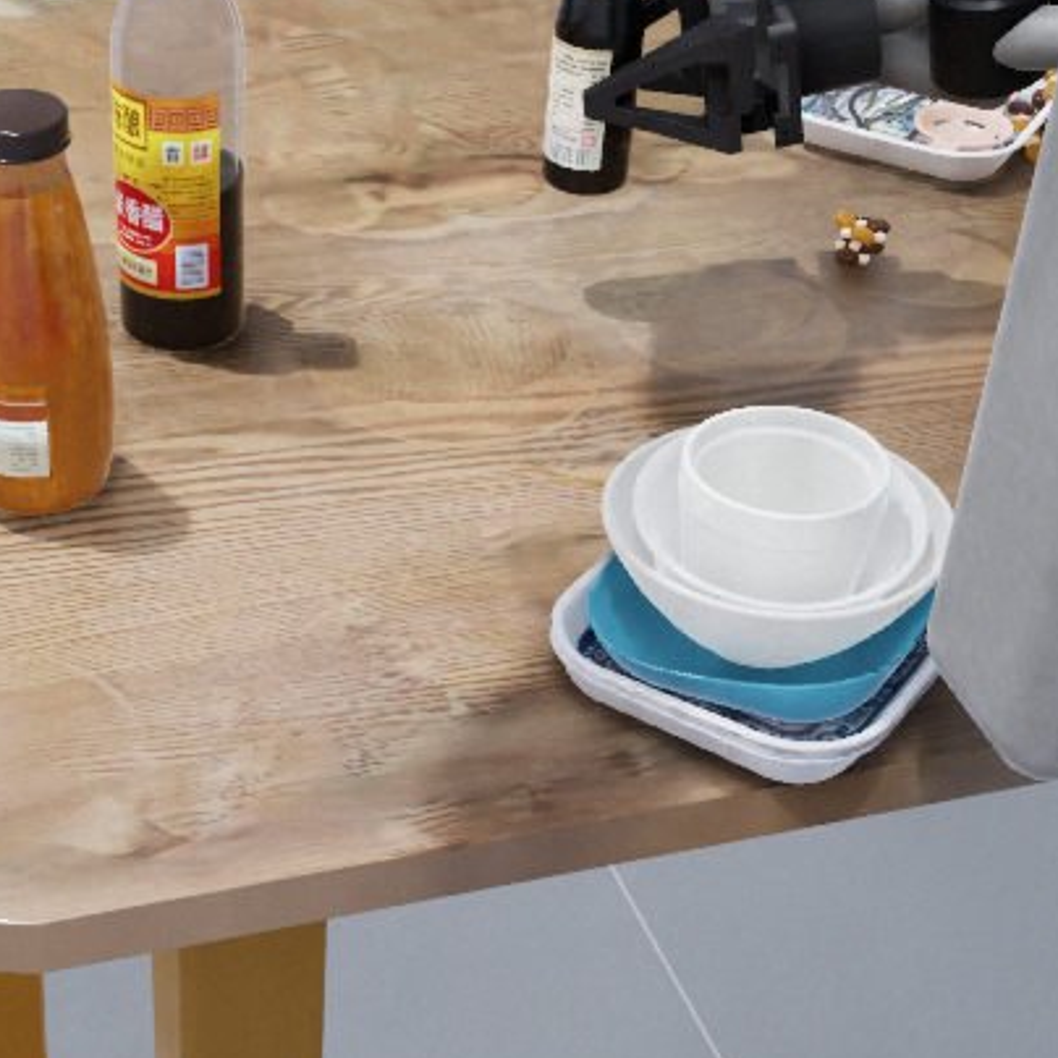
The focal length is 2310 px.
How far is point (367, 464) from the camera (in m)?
1.107
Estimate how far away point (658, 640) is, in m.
0.981
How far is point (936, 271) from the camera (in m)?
1.260
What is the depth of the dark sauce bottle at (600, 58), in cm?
114.0
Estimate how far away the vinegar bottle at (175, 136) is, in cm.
111.9
